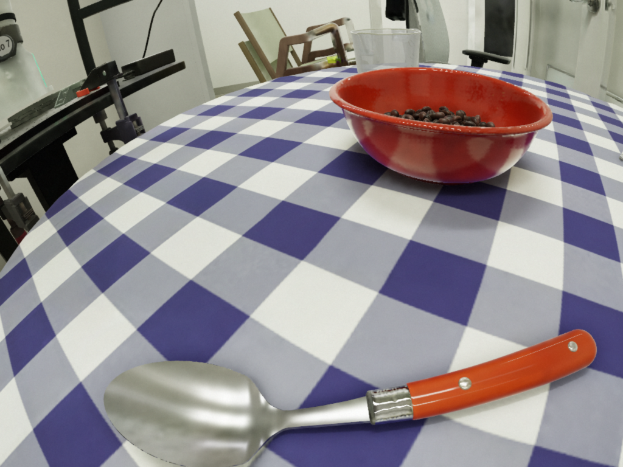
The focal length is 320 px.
How far do you reckon the surface at (241, 163) is from the surface at (419, 259) in inches? Just the number.
Answer: 6.9
Estimate the real-world distance between the spoon located at (150, 408) and the chair located at (271, 44). Report lengths in inches. Just the number.
Answer: 69.5
From the camera's point of view, is the red bowl located at (362, 109) or the spoon located at (150, 408) farther away?
Answer: red bowl
Which has the lower depth value, the chair located at (271, 44) or the surface at (105, 86)?
Answer: surface at (105, 86)
